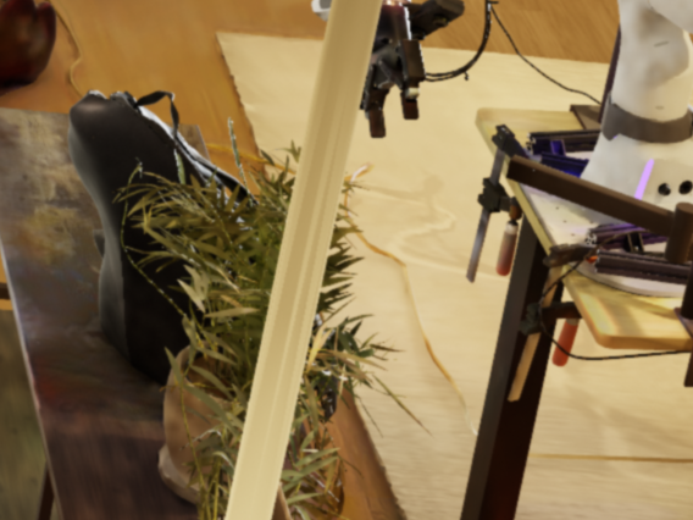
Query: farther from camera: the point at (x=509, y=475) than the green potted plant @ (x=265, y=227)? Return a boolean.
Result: true
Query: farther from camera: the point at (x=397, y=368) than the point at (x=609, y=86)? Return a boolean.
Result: true
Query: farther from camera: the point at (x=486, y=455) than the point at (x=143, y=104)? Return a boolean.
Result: true
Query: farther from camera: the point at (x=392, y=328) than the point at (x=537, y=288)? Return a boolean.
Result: true
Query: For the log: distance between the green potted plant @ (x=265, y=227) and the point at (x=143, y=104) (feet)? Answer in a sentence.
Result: A string stretched from the green potted plant @ (x=265, y=227) to the point at (x=143, y=104) would measure 1.1 feet.
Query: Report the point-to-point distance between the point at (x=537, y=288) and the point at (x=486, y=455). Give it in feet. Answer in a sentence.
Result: As the crow flies, the point at (x=537, y=288) to the point at (x=486, y=455) is 1.0 feet.
